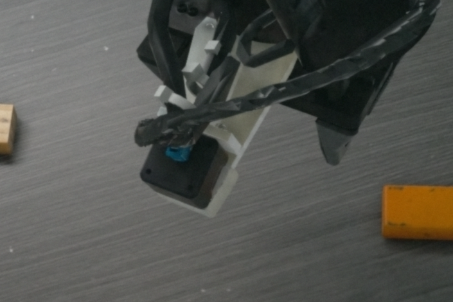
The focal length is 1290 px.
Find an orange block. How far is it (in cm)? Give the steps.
Position in the image: (435, 216)
Opposite edges: (433, 238), (435, 186)
Span in the image = √((435 − 433)² + (238 − 186)²) = 52 px
Actual span ≈ 3.1 cm
Distance = focal length × actual span / span in the image = 1290 × 3.1 / 52 = 76.9 cm
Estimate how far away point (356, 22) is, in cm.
51.9
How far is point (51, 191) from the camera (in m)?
0.807
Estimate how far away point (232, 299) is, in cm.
75.8
